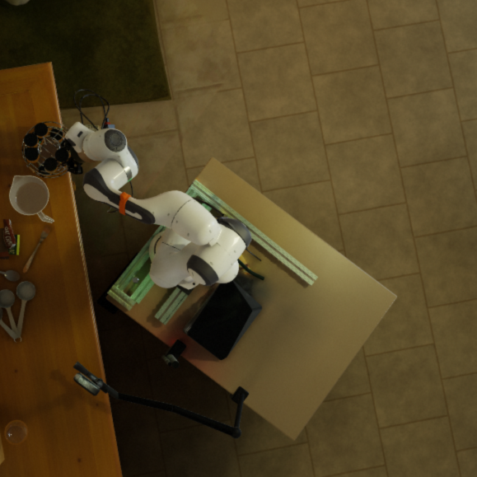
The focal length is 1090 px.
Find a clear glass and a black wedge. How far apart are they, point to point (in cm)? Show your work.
Clear glass: pixel (17, 428), depth: about 367.0 cm
Black wedge: pixel (231, 325), depth: about 371.4 cm
Offset in the image plane: about 79.6 cm
Depth offset = 371.4 - 367.0 = 4.4 cm
Total distance = sqrt(offset in the image plane^2 + depth offset^2) = sqrt(79.6^2 + 4.4^2) = 79.7 cm
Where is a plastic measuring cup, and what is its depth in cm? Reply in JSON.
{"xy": [32, 202], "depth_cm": 375.1}
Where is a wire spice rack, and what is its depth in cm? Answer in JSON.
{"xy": [48, 143], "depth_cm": 376.5}
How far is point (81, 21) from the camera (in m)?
4.69
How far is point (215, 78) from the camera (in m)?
4.71
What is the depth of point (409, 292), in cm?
467.3
